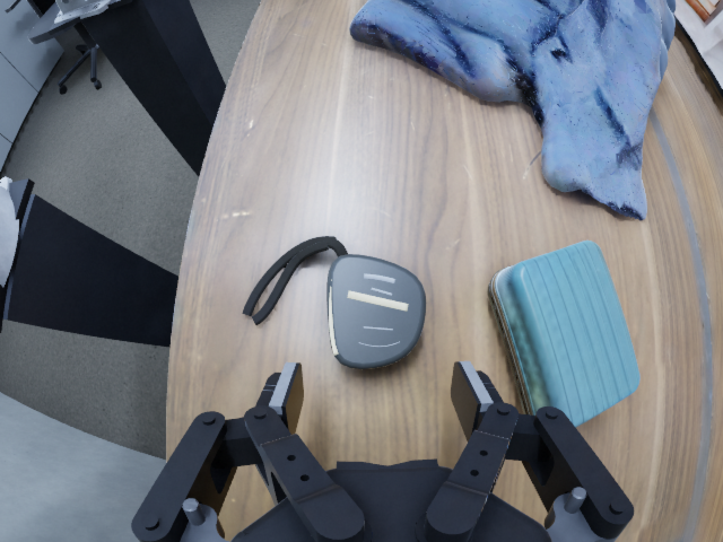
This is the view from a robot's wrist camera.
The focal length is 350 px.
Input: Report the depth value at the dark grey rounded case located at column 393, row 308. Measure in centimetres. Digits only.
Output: 20.3
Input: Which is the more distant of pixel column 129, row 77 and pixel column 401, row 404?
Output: pixel column 129, row 77
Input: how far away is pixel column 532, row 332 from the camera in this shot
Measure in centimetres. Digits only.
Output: 18.3
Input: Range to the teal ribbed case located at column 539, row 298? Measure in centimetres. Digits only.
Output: 18.4
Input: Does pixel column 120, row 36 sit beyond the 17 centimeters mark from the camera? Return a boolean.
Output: True
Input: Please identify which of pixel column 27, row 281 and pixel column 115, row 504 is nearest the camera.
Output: pixel column 27, row 281
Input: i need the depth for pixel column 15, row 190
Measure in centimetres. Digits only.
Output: 25.5
